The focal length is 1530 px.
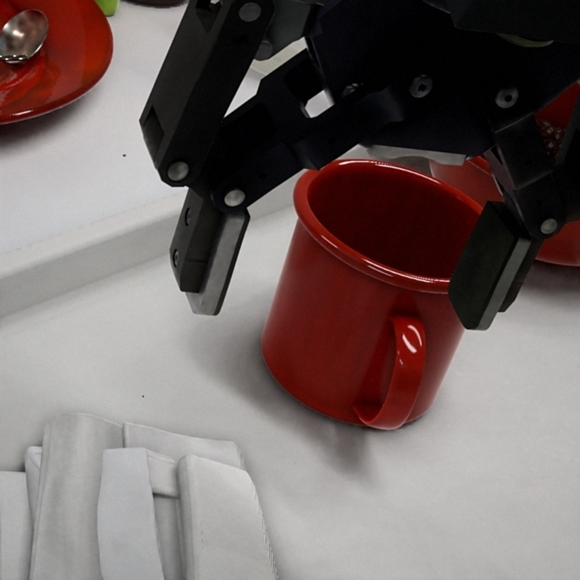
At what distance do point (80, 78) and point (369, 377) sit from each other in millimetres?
258

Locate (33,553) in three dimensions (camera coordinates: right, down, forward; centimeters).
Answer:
(-8.6, 8.9, 51.5)

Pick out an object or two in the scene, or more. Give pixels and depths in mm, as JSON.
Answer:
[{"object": "red mug", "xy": [360, 274], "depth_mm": 597}]

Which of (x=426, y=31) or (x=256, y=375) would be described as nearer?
(x=426, y=31)

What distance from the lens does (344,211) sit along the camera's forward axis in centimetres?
66.5

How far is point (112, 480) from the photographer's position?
549 mm

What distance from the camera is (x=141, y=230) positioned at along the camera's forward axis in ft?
2.213

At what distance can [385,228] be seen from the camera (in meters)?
0.674

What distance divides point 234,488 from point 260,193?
17.6 centimetres

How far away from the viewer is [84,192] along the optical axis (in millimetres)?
738

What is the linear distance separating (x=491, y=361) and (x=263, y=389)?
124 mm

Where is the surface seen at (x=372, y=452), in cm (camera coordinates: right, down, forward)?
(3.4, 6.7, 62.6)

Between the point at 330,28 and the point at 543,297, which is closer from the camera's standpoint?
the point at 330,28

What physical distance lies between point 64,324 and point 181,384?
2.23 inches

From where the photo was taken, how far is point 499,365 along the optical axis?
2.314 ft

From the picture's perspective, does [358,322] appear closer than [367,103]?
No

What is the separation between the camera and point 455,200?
657 mm

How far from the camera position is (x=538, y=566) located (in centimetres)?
59.7
